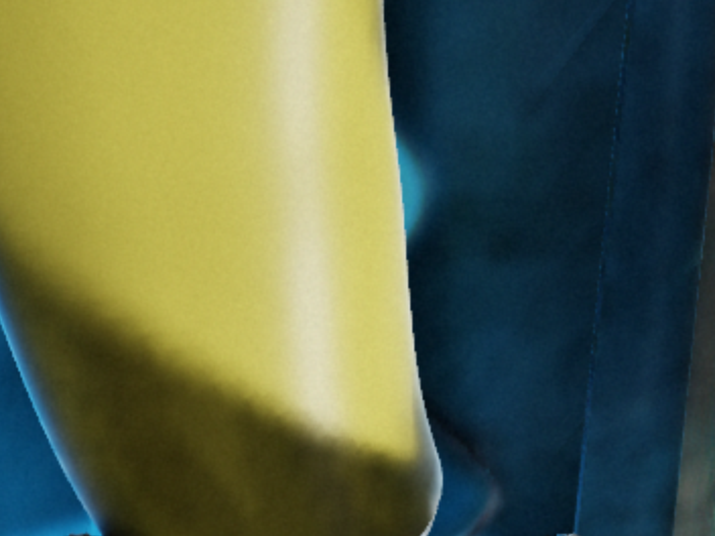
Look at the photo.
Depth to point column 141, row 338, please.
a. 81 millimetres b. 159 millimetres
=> a
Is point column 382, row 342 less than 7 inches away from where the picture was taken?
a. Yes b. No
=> a
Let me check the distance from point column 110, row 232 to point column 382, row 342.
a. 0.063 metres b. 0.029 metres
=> b
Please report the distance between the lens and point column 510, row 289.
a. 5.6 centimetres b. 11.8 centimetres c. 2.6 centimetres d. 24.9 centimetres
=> b
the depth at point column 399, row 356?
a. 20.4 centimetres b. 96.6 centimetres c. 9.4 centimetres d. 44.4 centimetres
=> c
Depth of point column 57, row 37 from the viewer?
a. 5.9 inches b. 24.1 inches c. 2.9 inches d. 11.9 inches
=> c
